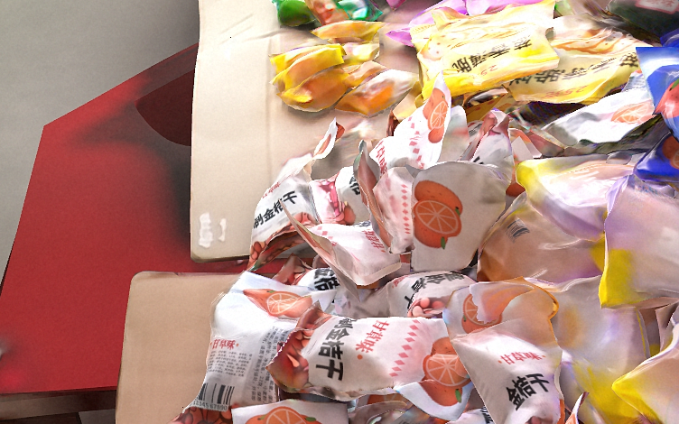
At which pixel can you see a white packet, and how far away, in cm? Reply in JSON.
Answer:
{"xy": [518, 366], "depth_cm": 117.7}

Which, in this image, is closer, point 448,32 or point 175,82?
point 448,32

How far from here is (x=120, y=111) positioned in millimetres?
2228

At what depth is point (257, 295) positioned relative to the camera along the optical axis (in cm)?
134.2

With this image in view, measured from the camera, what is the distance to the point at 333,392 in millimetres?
1233

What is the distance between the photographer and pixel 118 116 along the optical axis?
7.280 feet

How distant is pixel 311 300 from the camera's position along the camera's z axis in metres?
1.33

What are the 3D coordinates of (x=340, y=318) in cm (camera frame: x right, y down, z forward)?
(0.1, 7.1, 126.3)

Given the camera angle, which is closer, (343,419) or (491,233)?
(343,419)

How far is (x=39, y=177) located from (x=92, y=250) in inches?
7.07

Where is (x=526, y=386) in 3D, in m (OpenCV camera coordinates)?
(0.115, 0.107, 1.169)

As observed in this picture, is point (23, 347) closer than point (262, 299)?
No

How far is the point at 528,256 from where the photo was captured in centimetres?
131.9

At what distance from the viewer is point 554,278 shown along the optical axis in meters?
1.30

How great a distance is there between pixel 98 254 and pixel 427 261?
2.403ft

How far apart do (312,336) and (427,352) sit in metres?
0.08

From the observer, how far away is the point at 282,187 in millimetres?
1453

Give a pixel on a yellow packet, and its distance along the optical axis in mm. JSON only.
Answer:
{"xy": [504, 48], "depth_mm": 1523}

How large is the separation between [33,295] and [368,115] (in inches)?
20.47
